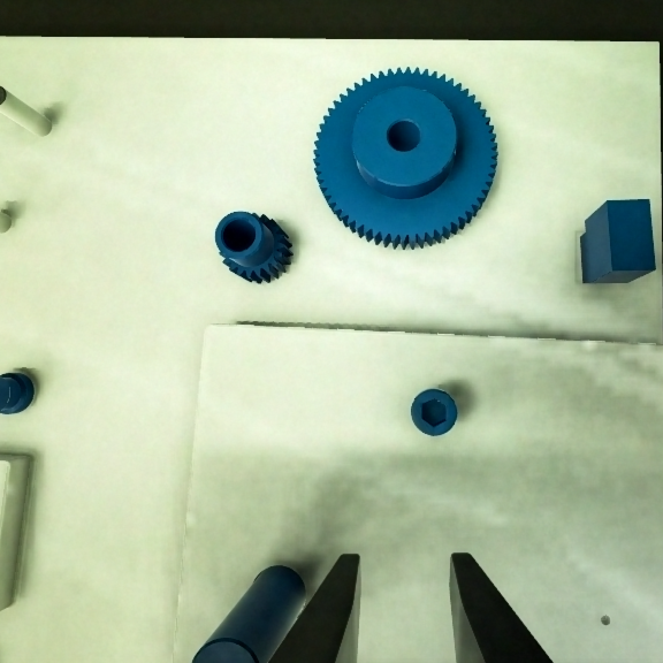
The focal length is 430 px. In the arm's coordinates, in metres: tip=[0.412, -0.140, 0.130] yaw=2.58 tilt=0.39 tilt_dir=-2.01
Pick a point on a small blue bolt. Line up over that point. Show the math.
Small blue bolt: pixel (435, 416)
Where the gripper would land: (408, 517)
Gap right in the picture ≈ 0.007 m
Gap up in the picture ≈ 0.032 m
Picture right, in the arm's axes = (cos(yaw), sin(yaw)) = (cos(2.58), sin(2.58)) = (-0.846, 0.533)
Picture up, in the arm's axes = (-sin(yaw), cos(yaw)) = (-0.533, -0.846)
Move = gap right · picture right + gap up · picture up = 0.007 · (-0.846, 0.533) + 0.032 · (-0.533, -0.846) = (-0.023, -0.023) m
Target = tip + move = (0.412, -0.140) + (-0.023, -0.023) = (0.389, -0.163) m
Distance to move = √((-0.023)² + (-0.023)²) = 0.033 m
Lined up before moving (within 0.02 m)? 0.033 ≥ 0.02, so no
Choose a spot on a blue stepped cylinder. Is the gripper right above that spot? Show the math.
Blue stepped cylinder: pixel (17, 393)
Where the gripper would land: (408, 517)
Gap right in the picture ≈ -0.136 m
Gap up in the picture ≈ 0.036 m
Picture right, in the arm's axes = (cos(yaw), sin(yaw)) = (cos(2.58), sin(2.58)) = (-0.846, 0.533)
Picture up, in the arm's axes = (-sin(yaw), cos(yaw)) = (-0.533, -0.846)
Move = gap right · picture right + gap up · picture up = -0.136 · (-0.846, 0.533) + 0.036 · (-0.533, -0.846) = (0.096, -0.103) m
Target = tip + move = (0.412, -0.140) + (0.096, -0.103) = (0.508, -0.243) m
Distance to move = √(0.096² + (-0.103)²) = 0.141 m
Lined up (within 0.02 m)? 0.141 ≥ 0.02, so no
